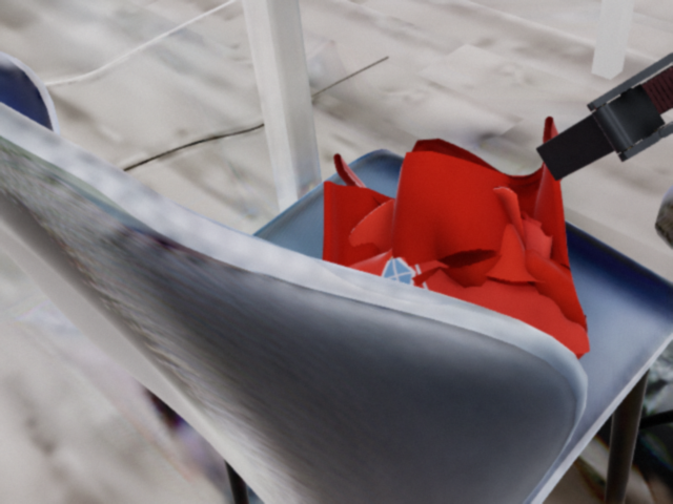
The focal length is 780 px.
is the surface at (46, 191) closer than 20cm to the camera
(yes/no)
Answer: no
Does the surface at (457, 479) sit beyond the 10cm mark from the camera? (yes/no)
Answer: yes
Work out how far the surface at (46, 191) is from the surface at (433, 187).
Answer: 40.5cm
